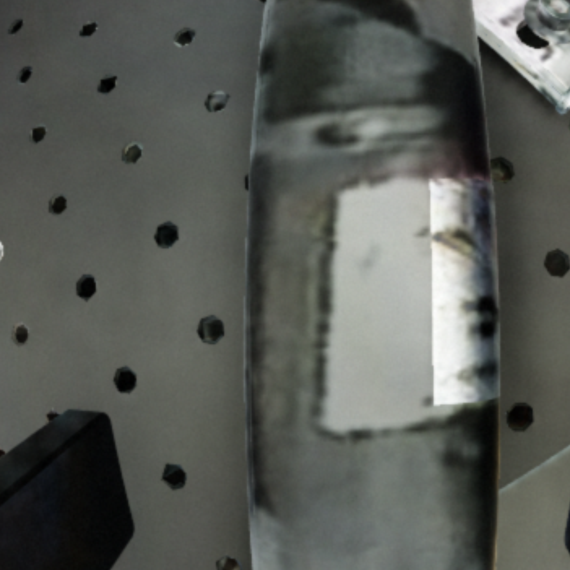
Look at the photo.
Which one is farther, camera-wise: the spot at pixel x=185, y=265 or the spot at pixel x=272, y=203? Format: JSON
Answer: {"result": "spot at pixel x=185, y=265"}
From where this photo was taken, how far away is the spot at pixel x=314, y=546 (mm)? Format: JSON
Answer: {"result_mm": 74}
Estimate how far from the lens the spot at pixel x=489, y=21 is. Use mm. Format: JSON
Answer: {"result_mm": 98}
Is the spot at pixel x=401, y=551 out past 100 mm from the camera? Format: JSON
Answer: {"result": false}
Determine the distance from the spot at pixel x=314, y=546 to the spot at pixel x=4, y=47. Use mm. Format: JSON
Answer: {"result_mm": 173}
What's the distance from my viewpoint to the spot at pixel x=127, y=155 (mm)? Format: JSON
Answer: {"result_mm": 125}
what depth is the spot at pixel x=4, y=47 at
Use mm. Format: JSON
Answer: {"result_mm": 140}
